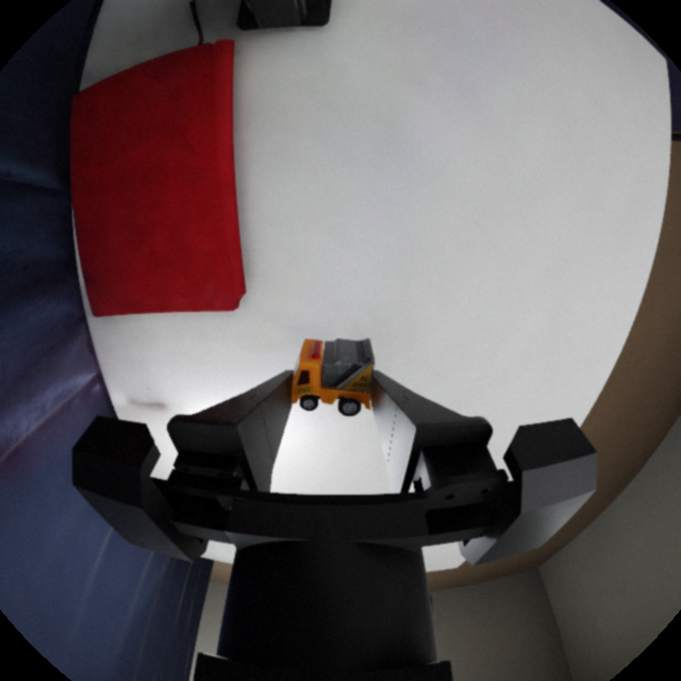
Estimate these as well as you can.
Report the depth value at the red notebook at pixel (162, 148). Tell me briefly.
Around 15.4 cm.
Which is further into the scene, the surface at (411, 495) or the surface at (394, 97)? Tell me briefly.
The farther one is the surface at (394, 97).
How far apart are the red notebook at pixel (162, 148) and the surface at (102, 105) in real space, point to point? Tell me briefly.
8.2 cm or so.
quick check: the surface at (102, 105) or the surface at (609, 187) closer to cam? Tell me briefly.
The surface at (102, 105).
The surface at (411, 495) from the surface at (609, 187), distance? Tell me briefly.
Roughly 30.5 cm in a straight line.
